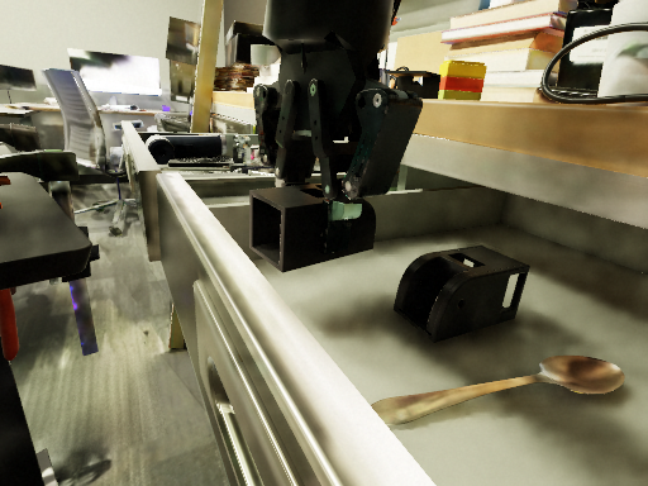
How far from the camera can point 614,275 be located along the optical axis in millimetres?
365

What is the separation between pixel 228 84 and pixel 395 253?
1044mm

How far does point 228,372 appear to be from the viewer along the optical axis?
12.0 centimetres

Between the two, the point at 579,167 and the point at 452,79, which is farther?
the point at 452,79

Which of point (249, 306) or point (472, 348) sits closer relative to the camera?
point (249, 306)

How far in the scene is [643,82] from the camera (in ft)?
0.98

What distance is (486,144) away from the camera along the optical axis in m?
0.32

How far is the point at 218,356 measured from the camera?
0.434ft

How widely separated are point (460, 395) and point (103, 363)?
1.46 m

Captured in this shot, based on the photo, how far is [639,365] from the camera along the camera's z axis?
232 millimetres

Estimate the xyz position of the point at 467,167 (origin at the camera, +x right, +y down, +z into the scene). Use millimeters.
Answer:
(135, -71, 340)

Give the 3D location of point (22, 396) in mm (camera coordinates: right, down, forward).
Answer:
(-957, 488, 1147)

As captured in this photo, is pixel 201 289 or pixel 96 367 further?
pixel 96 367

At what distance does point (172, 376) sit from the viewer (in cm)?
126.8

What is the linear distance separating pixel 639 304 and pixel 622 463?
0.20 metres

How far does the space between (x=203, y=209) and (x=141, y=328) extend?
1.51m

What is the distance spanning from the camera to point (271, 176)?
40.2 centimetres
